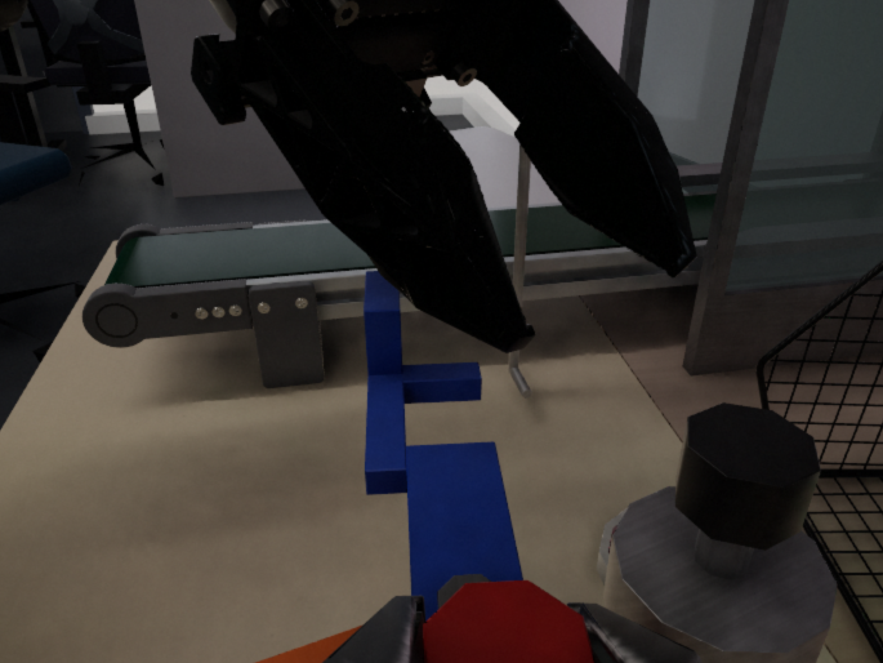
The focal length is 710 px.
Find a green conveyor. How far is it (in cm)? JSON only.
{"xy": [163, 289], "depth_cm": 42.4}
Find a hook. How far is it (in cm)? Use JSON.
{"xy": [520, 275], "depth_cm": 41.3}
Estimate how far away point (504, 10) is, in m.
0.162
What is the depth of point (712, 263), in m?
0.432
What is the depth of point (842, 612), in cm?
31.3
